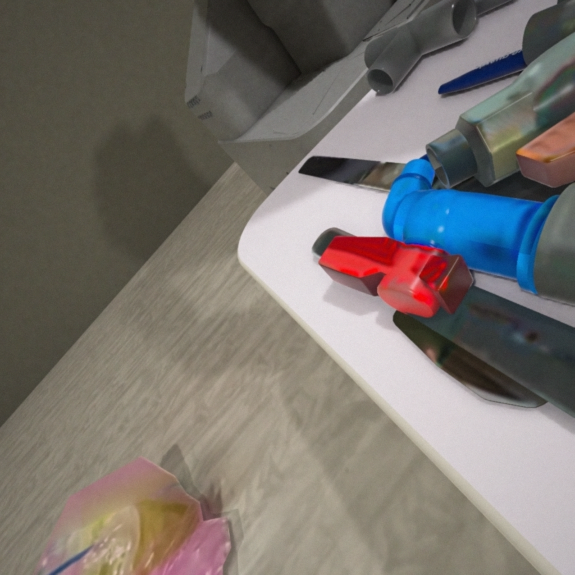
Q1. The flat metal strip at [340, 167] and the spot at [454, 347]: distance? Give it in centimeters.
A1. Approximately 17cm.

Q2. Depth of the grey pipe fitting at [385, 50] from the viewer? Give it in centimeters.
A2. Around 26cm.

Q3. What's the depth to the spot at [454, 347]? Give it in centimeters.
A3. I'd estimate 11cm.

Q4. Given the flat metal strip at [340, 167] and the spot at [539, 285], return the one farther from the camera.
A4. The flat metal strip at [340, 167] sits farther back.

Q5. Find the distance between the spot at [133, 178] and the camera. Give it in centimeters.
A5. That's 146cm.

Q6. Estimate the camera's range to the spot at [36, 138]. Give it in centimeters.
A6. Around 128cm.

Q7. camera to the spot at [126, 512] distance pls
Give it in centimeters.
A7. Close to 46cm.

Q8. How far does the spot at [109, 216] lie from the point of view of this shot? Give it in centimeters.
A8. Looks like 147cm.

